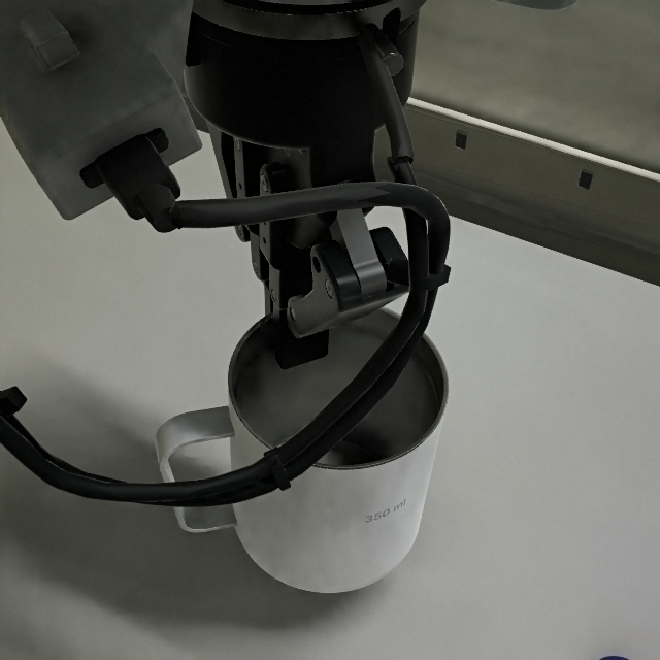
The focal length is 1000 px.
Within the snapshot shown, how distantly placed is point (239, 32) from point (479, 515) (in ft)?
0.946

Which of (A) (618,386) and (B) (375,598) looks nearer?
(B) (375,598)

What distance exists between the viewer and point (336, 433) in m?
0.284

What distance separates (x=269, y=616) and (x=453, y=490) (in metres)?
0.112

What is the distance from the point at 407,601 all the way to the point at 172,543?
0.114 meters

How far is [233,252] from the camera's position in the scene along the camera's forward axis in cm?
61.1

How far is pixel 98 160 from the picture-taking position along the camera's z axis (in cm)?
22.1

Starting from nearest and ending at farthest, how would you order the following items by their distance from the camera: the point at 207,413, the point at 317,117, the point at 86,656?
the point at 317,117 → the point at 207,413 → the point at 86,656

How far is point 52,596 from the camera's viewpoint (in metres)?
0.453

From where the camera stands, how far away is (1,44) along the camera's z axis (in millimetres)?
245

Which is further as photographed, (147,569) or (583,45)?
(583,45)

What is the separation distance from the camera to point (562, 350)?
0.561 m

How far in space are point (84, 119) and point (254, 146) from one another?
133mm

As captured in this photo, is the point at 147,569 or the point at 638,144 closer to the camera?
the point at 147,569

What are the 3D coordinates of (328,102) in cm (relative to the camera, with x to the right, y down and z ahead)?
(0.0, -6.7, 29.2)

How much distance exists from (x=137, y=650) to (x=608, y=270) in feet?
1.157

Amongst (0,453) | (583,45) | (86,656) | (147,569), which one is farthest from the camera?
(583,45)

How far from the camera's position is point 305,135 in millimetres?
299

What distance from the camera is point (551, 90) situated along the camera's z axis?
0.717 m

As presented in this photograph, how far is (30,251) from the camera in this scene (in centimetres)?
60.8

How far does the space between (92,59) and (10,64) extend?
0.075 feet

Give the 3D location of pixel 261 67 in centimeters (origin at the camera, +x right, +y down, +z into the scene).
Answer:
(-2.0, -7.5, 28.4)

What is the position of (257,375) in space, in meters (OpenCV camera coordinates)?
(-0.030, 0.019, 0.412)
